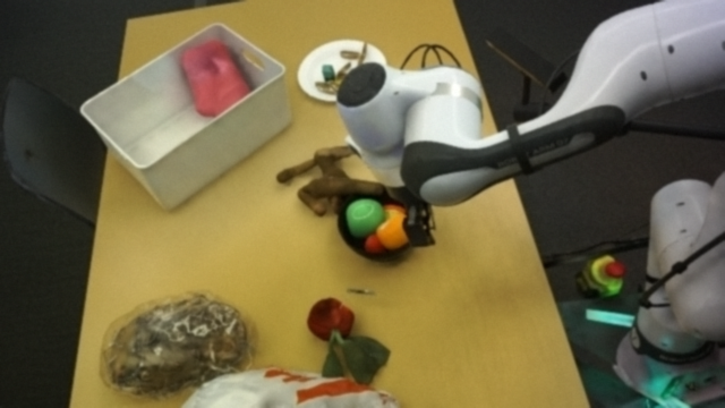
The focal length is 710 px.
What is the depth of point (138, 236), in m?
1.537
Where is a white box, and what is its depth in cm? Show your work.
Location: (173, 138)
Edges: (120, 163), (267, 55)
Apparent span = √((267 - 120)² + (163 - 55)²) = 182 px
Real span ≈ 40.8 cm
Distance = focal length · real span / apparent span = 710 · 40.8 / 182 = 159.2 cm
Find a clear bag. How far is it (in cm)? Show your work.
Location: (185, 345)
Edges: (98, 371), (253, 317)
Apparent span = √((253 - 98)² + (371 - 317)²) = 164 px
Real span ≈ 29.5 cm
Distance = focal length · real span / apparent span = 710 · 29.5 / 164 = 127.7 cm
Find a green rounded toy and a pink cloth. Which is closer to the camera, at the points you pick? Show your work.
Green rounded toy: at (369, 211), depth ≈ 139.8 cm
Pink cloth: at (214, 75), depth ≈ 168.7 cm
Comparison: 139.8 < 168.7
Closer to the camera: green rounded toy
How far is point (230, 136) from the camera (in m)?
1.571
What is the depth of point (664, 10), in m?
0.754
